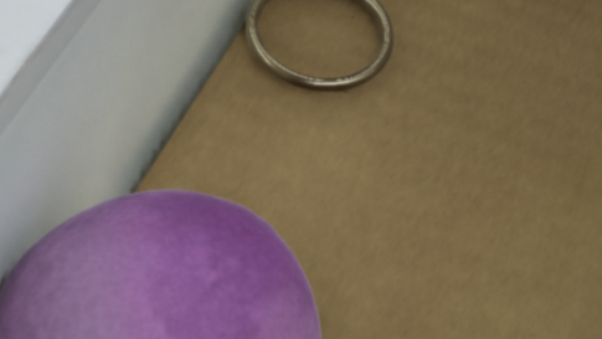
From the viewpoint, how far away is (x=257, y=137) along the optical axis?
44.7 cm

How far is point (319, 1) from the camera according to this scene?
475 millimetres

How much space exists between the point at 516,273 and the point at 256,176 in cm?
6.2

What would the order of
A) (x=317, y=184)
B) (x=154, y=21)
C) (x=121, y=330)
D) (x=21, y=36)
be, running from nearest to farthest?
(x=21, y=36), (x=121, y=330), (x=154, y=21), (x=317, y=184)

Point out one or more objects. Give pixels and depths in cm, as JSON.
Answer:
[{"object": "metal ring", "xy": [389, 32], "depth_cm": 46.7}]

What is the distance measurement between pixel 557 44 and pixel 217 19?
0.083m

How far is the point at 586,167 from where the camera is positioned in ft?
1.476

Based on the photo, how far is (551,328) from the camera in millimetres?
419

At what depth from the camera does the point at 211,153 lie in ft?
1.453

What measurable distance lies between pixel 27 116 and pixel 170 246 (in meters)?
0.035

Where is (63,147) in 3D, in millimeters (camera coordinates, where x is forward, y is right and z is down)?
(380, -46, -4)

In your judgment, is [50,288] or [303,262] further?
[303,262]

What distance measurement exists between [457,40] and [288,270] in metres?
0.124

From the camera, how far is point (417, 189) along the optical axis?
44.2cm

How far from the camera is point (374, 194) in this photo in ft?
1.444

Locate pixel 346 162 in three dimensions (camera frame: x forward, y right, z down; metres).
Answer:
(0.445, 0.010, -0.002)

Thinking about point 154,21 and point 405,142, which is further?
point 405,142

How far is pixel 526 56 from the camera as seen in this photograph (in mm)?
472
